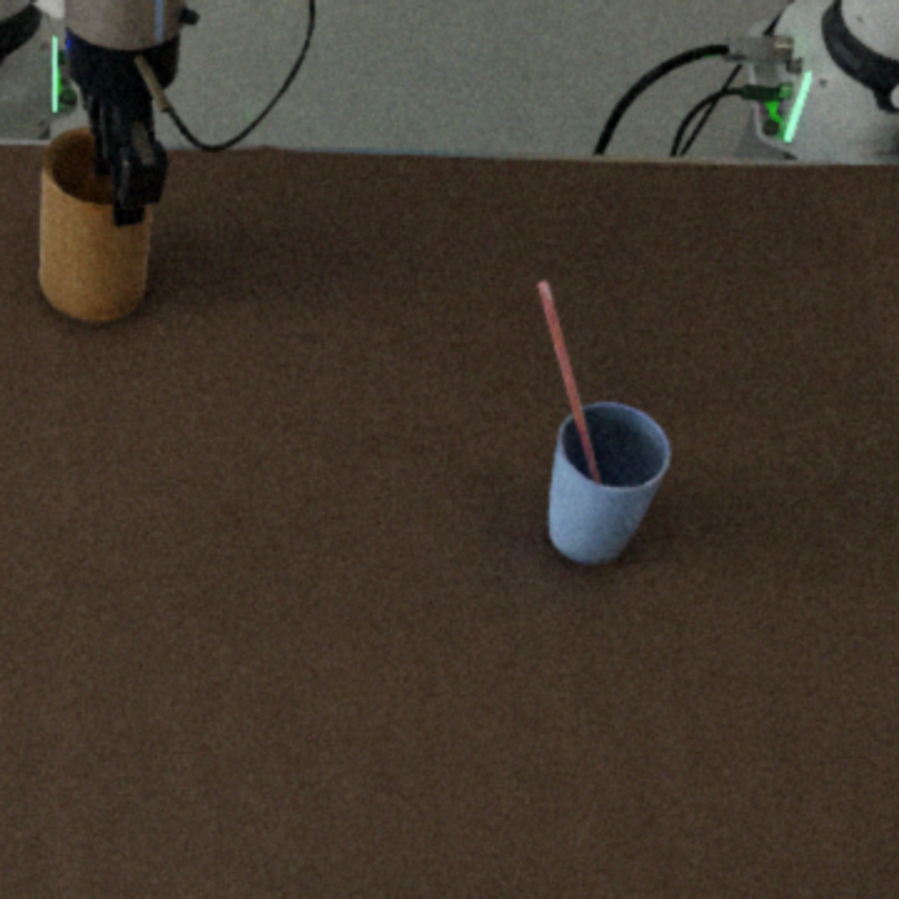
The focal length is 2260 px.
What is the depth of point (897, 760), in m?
1.563
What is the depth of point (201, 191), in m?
1.814
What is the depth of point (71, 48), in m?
1.480
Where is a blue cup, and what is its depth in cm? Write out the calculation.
Location: (623, 470)
Opposite edges: (565, 556), (631, 407)
Size in pixels = √((631 − 565)² + (556 − 407)²) = 163 px
Physical size ≈ 12.0 cm
Distance = focal length × physical size / size in pixels = 2260 × 12.0 / 163 = 166.4 cm
